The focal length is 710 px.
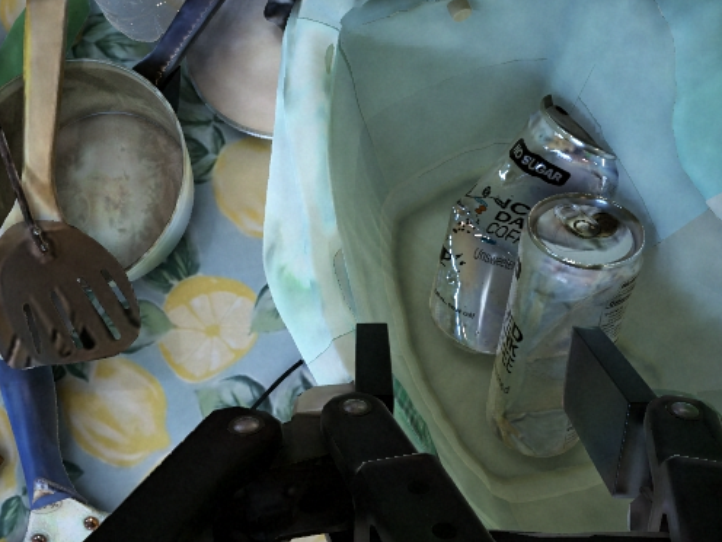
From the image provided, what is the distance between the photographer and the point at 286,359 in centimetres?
48.0

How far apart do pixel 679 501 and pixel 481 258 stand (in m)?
0.31

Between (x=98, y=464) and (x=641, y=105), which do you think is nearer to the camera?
(x=641, y=105)

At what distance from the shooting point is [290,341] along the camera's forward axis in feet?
1.58

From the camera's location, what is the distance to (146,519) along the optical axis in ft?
0.31

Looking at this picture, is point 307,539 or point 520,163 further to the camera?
point 307,539

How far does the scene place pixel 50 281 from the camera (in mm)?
441

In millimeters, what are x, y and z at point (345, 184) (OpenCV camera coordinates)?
(-7, -41, 339)

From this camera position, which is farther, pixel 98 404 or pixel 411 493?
pixel 98 404

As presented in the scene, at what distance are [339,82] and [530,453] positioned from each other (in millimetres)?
232

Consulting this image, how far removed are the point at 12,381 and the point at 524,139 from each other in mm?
351

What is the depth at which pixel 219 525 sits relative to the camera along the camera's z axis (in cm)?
12.7

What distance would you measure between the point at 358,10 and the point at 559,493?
0.28 metres

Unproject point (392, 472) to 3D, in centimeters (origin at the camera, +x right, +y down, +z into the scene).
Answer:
(0.4, 2.8, 9.8)

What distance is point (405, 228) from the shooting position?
1.559ft

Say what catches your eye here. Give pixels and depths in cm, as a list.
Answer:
- cream utensil [50,40]: 47.5 cm
- window squeegee [64,526]: 45.4 cm
- orange handled spatula [29,270]: 44.3 cm

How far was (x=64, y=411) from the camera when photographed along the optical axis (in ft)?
1.60

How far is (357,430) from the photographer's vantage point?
116 millimetres
